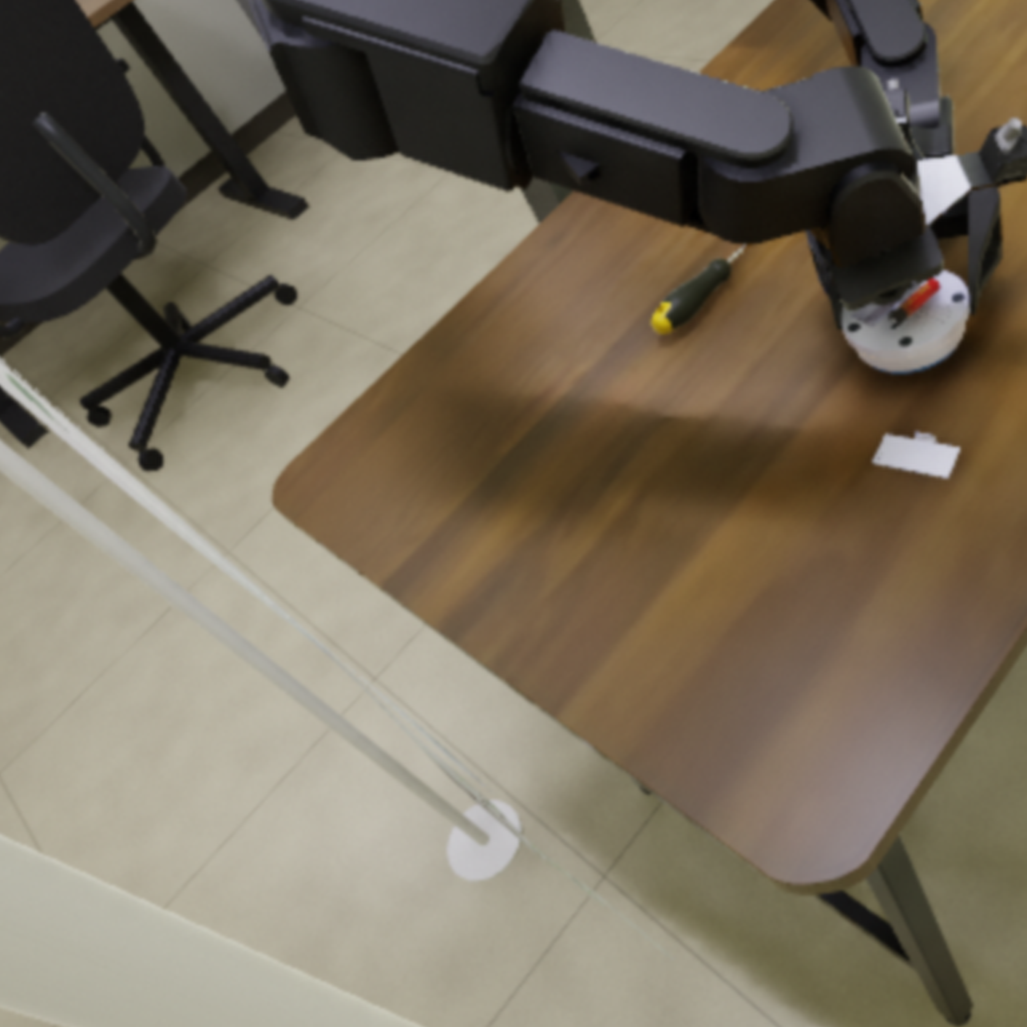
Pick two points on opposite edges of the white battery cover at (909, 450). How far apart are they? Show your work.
True size ≈ 5.1 cm
Edge pixels: (880, 445), (954, 459)
Size in the image = sqrt((954 - 880)^2 + (459 - 445)^2) = 75 px
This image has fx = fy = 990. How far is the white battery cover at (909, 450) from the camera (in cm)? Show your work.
Distance from the camera = focal length * true size / size in the image = 990 * 5.1 / 75 = 67.3 cm
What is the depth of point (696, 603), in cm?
66.0
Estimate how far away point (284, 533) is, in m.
2.089
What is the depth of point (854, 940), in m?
1.198
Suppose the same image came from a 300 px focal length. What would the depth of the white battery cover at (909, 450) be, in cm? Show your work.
Distance from the camera = focal length * true size / size in the image = 300 * 5.1 / 75 = 20.4 cm
